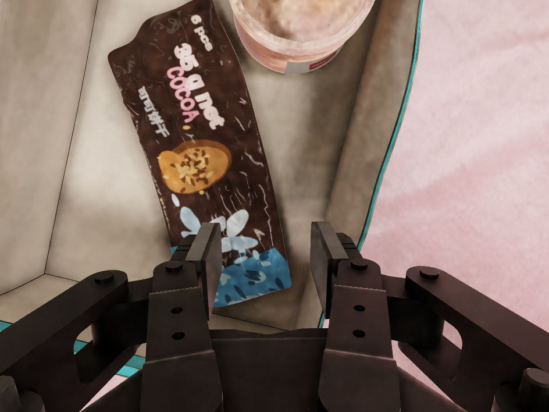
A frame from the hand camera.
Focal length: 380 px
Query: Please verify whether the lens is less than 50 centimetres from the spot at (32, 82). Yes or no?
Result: Yes
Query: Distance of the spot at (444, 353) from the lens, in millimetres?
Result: 106 millimetres
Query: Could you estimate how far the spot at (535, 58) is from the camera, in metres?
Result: 0.290 metres
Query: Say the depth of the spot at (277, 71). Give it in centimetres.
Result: 27.5 centimetres
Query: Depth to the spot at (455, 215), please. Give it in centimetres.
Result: 29.4 centimetres
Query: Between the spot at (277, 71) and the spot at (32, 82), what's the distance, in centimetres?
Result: 15.3 centimetres
